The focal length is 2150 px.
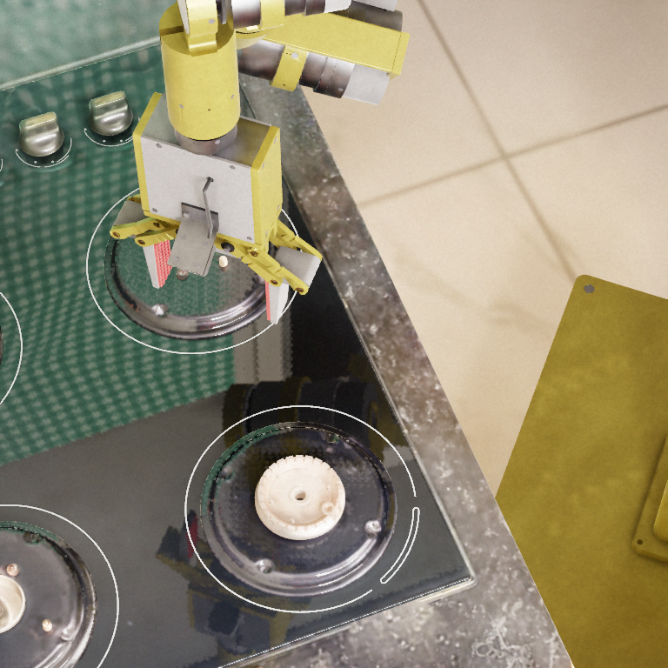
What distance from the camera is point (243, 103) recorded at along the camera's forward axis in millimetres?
1970

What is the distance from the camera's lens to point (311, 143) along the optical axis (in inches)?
76.80

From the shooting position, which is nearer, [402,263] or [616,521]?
[616,521]

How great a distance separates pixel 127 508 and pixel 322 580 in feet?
0.567

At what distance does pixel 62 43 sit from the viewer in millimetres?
2010

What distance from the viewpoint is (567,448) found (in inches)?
97.30

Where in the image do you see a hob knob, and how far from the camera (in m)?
[41, 137], 1.928 m

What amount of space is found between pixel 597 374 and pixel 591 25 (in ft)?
2.704

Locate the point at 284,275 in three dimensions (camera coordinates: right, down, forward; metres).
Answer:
(-0.035, -0.042, 1.534)

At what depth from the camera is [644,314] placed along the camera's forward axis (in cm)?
256.9

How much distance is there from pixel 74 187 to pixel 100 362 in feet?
0.607

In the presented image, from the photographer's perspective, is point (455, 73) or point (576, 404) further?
point (455, 73)

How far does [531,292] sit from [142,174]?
1498mm

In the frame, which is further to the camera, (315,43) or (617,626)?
(617,626)

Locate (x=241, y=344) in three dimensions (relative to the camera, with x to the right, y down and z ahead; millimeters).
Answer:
(-79, 9, 1833)

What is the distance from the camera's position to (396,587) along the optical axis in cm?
171.5

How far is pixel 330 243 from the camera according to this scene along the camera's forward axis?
1.893m

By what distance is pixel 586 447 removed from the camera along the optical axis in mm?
2472
